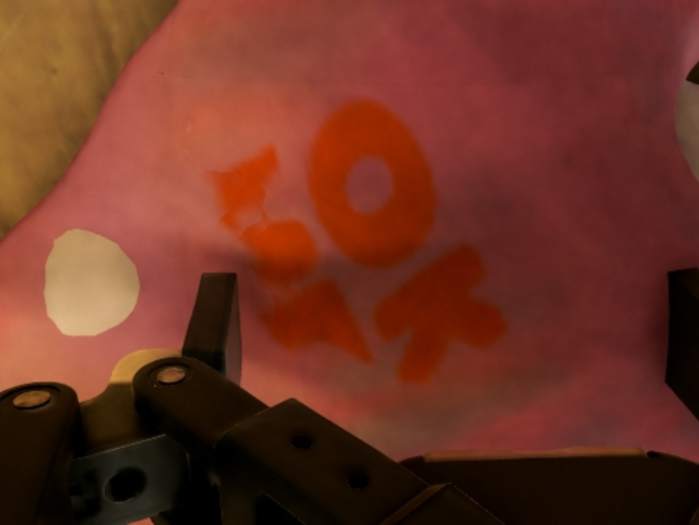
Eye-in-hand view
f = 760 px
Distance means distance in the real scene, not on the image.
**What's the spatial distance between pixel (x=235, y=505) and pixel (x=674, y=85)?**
Roughly 13.3 cm.

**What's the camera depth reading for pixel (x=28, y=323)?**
The camera is 18.5 cm from pixel (x=28, y=323).

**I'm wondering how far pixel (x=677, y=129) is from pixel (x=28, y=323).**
About 16.4 cm apart.

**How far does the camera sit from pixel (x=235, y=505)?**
Its depth is about 9.6 cm.

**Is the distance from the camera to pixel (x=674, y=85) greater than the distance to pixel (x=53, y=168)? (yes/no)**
No.

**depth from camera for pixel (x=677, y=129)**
Around 18.5 cm.

